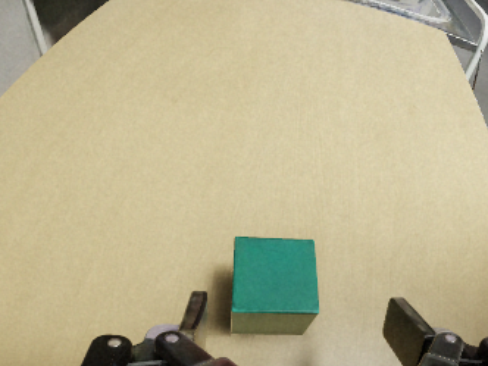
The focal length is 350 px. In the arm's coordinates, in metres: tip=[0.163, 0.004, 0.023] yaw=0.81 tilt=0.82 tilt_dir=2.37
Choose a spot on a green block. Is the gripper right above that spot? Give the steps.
Green block: at (287, 265)
Going straight down, the gripper lands at: (277, 337)
Gap right in the picture: about -0.001 m
Gap up in the picture: about 0.031 m
Picture right, in the arm's axes = (cos(yaw), sin(yaw)) = (cos(0.81), sin(0.81)) = (0.689, 0.724)
Picture up, in the arm's axes = (-sin(yaw), cos(yaw)) = (-0.724, 0.689)
Move = gap right * picture right + gap up * picture up = -0.001 * (0.689, 0.724) + 0.031 * (-0.724, 0.689) = (-0.023, 0.021) m
Target = tip + move = (0.163, 0.004) + (-0.023, 0.021) = (0.140, 0.025) m
Length of the move = sqrt((-0.023)^2 + 0.021^2) = 0.031 m
Lined up (within 0.02 m)? 0.031 >= 0.02, so no
